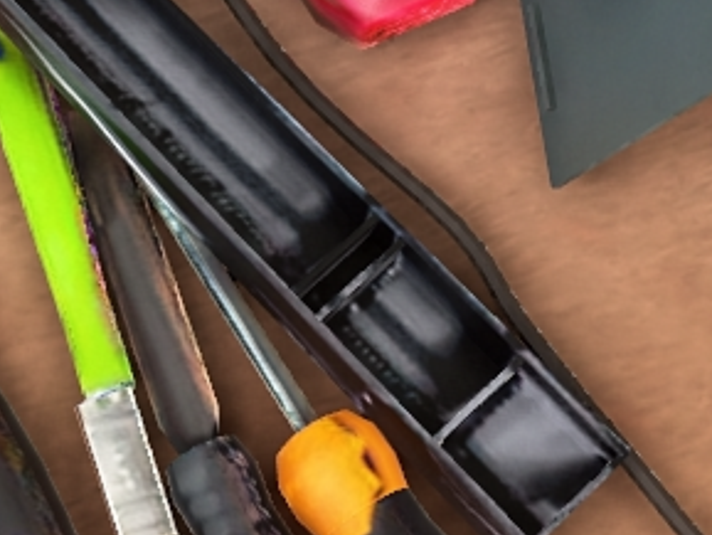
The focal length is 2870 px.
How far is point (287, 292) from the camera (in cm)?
59.9
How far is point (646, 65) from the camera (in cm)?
60.3
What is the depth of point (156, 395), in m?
0.60
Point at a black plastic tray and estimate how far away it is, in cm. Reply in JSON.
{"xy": [316, 237], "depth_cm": 61.6}
